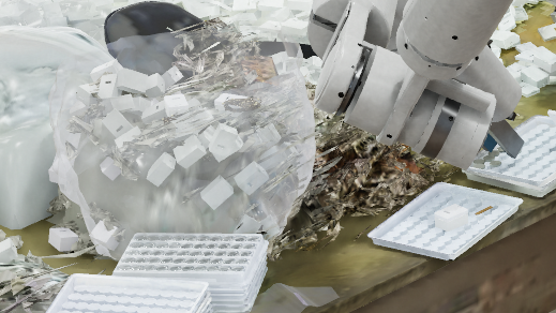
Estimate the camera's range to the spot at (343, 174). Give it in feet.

12.5 ft.

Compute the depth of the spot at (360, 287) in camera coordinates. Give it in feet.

12.0 ft.

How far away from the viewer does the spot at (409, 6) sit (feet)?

10.7 ft.

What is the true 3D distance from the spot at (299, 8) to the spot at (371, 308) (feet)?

1.5 ft.

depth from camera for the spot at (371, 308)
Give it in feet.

12.4 ft.

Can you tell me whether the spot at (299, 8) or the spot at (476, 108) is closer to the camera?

The spot at (476, 108).

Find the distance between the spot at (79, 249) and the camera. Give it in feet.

12.3 ft.

